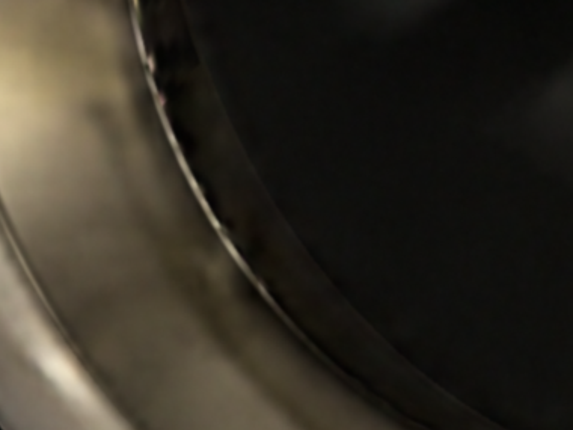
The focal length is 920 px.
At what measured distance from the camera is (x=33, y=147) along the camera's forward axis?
0.238 ft

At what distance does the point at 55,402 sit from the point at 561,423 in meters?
0.04

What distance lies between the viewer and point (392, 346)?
0.07 metres

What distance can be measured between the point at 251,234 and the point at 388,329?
0.042 ft

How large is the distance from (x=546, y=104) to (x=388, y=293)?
26 millimetres

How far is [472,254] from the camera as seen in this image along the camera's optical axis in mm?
74

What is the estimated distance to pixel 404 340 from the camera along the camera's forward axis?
0.07 metres

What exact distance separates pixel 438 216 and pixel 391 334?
0.036ft

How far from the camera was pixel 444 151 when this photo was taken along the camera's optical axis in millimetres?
75

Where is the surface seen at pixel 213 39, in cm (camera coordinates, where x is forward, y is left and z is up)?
(6.8, 0.5, 1.3)

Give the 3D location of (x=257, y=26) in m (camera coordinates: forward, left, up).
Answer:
(0.070, 0.002, 0.014)

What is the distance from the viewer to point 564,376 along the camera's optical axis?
0.07 meters

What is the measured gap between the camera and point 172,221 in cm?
7.4

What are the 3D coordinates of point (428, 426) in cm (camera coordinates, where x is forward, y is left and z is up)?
(7.7, -1.2, -1.8)

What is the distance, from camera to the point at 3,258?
7.1 cm

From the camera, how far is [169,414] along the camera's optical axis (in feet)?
0.23
